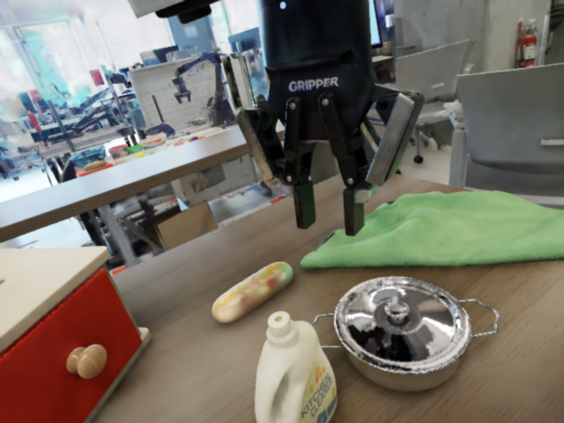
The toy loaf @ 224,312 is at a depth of 32.7 centimeters.
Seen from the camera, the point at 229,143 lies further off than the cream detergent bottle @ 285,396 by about 29.2 centimeters.
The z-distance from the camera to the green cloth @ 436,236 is 37.7 centimeters.
